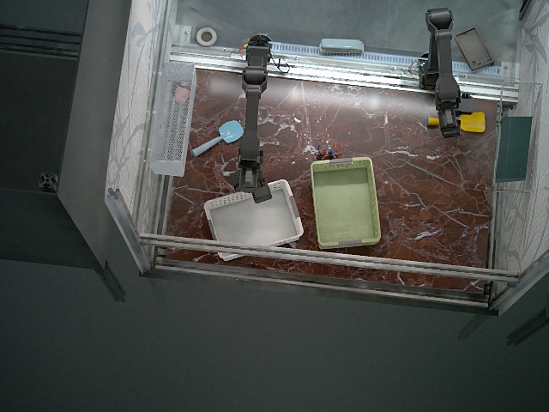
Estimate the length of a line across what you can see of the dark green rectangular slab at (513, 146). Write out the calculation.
Actual size ~ 21.7 cm
Edge pixels: (510, 181), (517, 116)
Apparent size = sqrt((517 - 510)**2 + (181 - 116)**2) = 65 px
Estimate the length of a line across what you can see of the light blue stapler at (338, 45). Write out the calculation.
Actual size ~ 16.0 cm
Edge pixels: (319, 45), (363, 45)
Apparent size = 363 - 319 = 44 px
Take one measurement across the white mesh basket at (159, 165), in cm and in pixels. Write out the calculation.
Actual size ~ 36.6 cm
Edge pixels: (165, 175), (181, 63)
Apparent size = sqrt((181 - 165)**2 + (175 - 63)**2) = 113 px
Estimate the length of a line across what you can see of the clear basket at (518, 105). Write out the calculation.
Actual size ~ 36.3 cm
Edge pixels: (513, 192), (521, 81)
Apparent size = sqrt((521 - 513)**2 + (192 - 81)**2) = 111 px
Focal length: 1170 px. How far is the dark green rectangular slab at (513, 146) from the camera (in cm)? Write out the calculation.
Depth = focal length * actual size / apparent size = 1170 * 21.7 / 65 = 390.6 cm
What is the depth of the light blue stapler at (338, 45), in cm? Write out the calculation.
Depth = focal length * actual size / apparent size = 1170 * 16.0 / 44 = 425.5 cm
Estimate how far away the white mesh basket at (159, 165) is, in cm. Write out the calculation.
Depth = focal length * actual size / apparent size = 1170 * 36.6 / 113 = 379.0 cm
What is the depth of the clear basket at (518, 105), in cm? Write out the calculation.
Depth = focal length * actual size / apparent size = 1170 * 36.3 / 111 = 382.6 cm
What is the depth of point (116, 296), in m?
4.647
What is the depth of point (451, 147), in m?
4.106
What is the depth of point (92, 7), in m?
3.310
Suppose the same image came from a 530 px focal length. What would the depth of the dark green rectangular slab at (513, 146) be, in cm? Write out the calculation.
Depth = focal length * actual size / apparent size = 530 * 21.7 / 65 = 176.9 cm
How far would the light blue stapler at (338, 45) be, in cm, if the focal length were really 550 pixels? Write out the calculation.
Depth = focal length * actual size / apparent size = 550 * 16.0 / 44 = 200.0 cm
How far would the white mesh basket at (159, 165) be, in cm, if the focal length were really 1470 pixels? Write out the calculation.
Depth = focal length * actual size / apparent size = 1470 * 36.6 / 113 = 476.1 cm
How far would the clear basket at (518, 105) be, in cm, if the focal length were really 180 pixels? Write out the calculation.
Depth = focal length * actual size / apparent size = 180 * 36.3 / 111 = 58.9 cm
